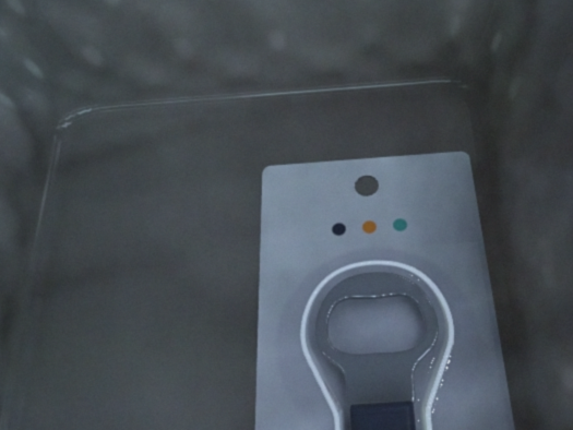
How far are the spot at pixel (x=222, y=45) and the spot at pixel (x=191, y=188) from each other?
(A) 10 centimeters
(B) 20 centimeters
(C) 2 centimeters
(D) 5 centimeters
(D) 5 centimeters
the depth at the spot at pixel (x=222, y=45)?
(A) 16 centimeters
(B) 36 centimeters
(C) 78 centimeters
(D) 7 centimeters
(A) 16 centimeters
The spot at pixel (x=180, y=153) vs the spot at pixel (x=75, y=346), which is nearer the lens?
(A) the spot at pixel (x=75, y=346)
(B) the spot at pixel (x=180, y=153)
(A) the spot at pixel (x=75, y=346)
